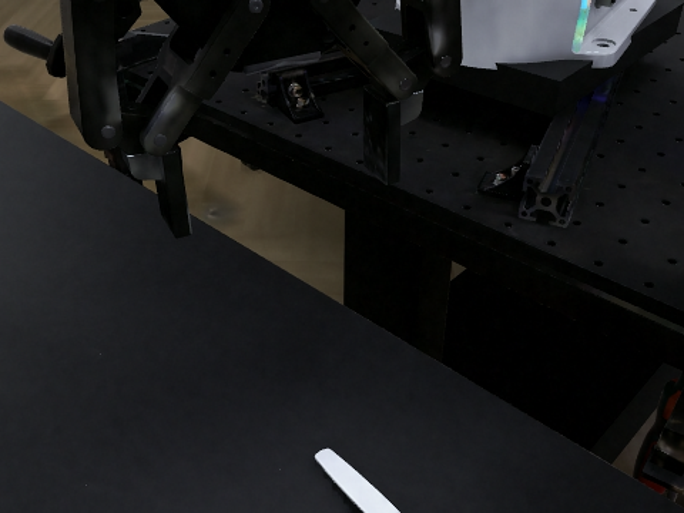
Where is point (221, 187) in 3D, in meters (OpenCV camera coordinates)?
(-0.310, -0.178, 2.059)

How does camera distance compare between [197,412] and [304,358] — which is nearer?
[197,412]

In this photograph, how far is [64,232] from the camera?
0.557 m

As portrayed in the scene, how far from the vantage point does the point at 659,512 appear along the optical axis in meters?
0.376

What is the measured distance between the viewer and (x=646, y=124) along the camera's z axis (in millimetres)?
618

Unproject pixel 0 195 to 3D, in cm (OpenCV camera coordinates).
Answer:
(-25.8, -4.6, 59.6)

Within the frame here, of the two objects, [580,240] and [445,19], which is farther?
[580,240]

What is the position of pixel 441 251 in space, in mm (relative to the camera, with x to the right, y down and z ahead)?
(65, -3, 531)

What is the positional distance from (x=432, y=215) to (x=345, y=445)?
0.600 ft

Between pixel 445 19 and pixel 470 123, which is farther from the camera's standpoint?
pixel 470 123

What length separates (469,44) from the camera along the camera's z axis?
0.569 metres

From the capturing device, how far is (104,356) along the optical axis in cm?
45.5

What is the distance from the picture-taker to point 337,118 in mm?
623

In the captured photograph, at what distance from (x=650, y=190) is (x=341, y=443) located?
27.9cm

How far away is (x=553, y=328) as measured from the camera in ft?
4.398

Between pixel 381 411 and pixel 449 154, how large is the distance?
0.734ft

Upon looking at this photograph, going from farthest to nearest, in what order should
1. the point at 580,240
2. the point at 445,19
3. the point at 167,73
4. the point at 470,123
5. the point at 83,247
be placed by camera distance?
the point at 470,123, the point at 83,247, the point at 580,240, the point at 445,19, the point at 167,73

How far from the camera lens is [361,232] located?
0.672m

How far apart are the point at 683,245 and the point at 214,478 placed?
30.3 centimetres

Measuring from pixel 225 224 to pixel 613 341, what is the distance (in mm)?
958

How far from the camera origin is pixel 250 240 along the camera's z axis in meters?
1.867

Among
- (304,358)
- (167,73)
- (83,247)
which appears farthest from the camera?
(83,247)

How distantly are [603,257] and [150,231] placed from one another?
0.979 ft
